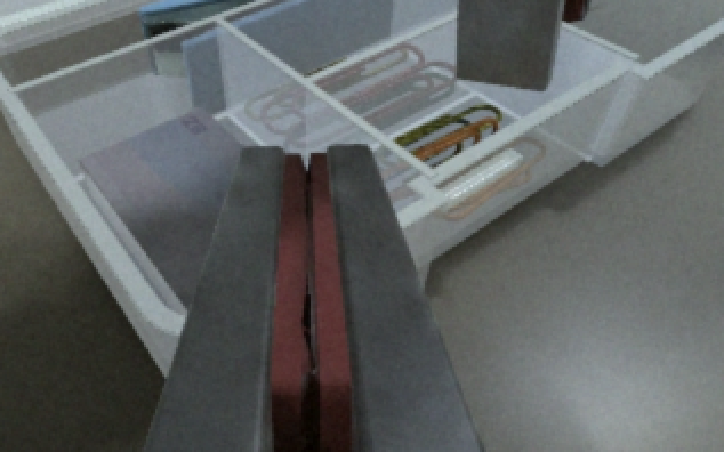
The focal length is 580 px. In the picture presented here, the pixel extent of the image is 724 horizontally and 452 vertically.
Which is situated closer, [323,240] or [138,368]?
[323,240]

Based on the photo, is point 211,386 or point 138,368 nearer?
point 211,386

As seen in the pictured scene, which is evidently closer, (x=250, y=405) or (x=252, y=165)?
(x=250, y=405)

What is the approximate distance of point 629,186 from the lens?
129 mm

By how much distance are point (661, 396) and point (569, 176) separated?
5.0 centimetres

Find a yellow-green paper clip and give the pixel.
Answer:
[446, 117]

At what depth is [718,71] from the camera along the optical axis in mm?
162

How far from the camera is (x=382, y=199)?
58 mm

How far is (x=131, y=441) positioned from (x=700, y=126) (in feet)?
0.454

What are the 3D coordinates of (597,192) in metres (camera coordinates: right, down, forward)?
(0.047, -0.007, 0.127)

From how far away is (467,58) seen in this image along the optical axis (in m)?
0.119

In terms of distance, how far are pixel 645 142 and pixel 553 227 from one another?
0.038 m

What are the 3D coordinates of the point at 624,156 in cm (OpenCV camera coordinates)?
(5.6, -1.5, 13.6)

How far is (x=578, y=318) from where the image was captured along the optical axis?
105 millimetres

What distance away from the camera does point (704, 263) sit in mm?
116

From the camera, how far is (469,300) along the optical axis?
10.6cm

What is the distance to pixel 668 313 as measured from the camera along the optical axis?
0.107 metres

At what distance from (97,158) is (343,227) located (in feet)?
0.247
